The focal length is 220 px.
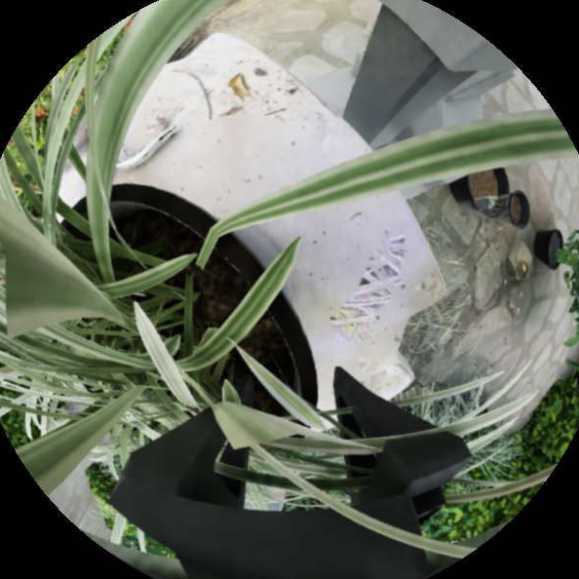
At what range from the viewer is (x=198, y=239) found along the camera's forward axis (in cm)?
9.9

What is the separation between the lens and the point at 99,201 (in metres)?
0.037

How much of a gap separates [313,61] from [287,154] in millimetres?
988

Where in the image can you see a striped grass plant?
(103, 268)

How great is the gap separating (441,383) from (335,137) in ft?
4.911

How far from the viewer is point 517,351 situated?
0.973 m

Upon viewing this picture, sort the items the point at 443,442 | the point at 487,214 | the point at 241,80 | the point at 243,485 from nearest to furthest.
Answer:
the point at 443,442 → the point at 243,485 → the point at 241,80 → the point at 487,214

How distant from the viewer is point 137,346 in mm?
90

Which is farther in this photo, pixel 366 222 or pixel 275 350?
pixel 366 222

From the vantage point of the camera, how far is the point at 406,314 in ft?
0.787

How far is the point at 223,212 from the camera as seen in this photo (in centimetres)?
22.0

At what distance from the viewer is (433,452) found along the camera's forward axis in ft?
0.108

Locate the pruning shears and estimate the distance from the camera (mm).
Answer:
(151, 145), 184 mm

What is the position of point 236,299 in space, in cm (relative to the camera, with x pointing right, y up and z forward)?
(-2.6, -0.5, 10.6)

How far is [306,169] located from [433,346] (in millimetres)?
1197

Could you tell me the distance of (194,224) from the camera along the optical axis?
2.64 inches

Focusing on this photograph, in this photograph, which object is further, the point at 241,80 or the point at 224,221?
the point at 241,80

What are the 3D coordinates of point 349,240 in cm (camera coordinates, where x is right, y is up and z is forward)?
(6.2, 5.1, 21.9)

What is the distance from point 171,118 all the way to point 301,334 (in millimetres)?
291
